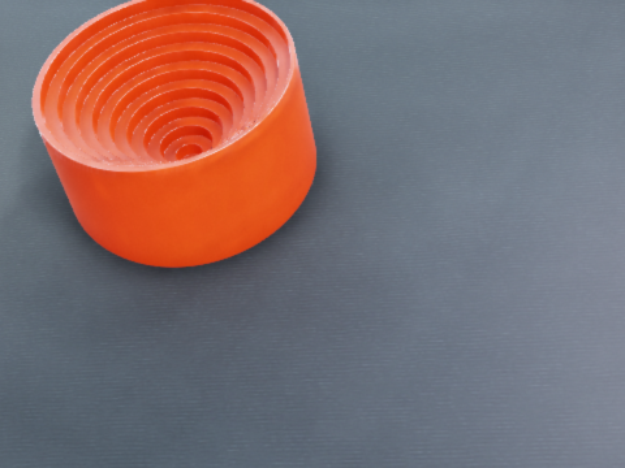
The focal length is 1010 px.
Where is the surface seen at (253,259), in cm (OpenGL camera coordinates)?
(-2.1, -0.9, -36.3)

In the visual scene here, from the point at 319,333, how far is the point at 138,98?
0.396 ft

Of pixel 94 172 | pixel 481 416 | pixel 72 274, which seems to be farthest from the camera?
pixel 72 274

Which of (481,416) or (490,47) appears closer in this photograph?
(481,416)

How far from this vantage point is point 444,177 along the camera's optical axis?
377 mm

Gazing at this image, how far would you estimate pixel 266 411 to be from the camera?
1.057 ft

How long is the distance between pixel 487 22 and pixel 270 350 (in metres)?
0.181

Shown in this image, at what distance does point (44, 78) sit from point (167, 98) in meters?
0.048

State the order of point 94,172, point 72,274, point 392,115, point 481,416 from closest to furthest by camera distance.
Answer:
point 481,416, point 94,172, point 72,274, point 392,115

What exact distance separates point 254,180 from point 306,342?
0.058 m

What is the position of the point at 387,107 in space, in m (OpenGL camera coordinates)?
(0.030, 0.051, -0.404)

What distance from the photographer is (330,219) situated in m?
0.370

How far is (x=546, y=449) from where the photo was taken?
0.992ft

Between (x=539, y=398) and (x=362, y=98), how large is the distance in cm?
15.1

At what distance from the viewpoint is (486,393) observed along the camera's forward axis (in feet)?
1.040

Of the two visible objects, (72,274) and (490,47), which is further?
(490,47)

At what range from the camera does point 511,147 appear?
1.254 ft

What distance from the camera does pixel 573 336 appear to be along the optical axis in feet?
1.071

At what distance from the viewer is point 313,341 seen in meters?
0.337

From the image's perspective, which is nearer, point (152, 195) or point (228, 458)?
point (228, 458)

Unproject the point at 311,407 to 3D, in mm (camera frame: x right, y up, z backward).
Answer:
(0, -55, -321)

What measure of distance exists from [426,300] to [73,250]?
0.132 m

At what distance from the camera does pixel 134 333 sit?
13.70 inches
